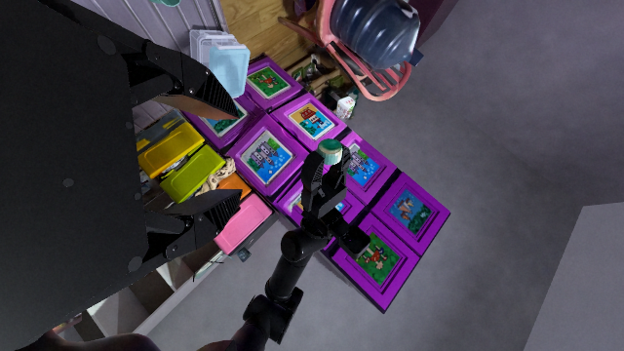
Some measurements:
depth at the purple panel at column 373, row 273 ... 101 centimeters
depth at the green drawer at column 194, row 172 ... 102 centimeters
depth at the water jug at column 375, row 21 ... 87 centimeters
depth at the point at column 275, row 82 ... 131 centimeters
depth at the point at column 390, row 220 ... 109 centimeters
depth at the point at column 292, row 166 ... 108 centimeters
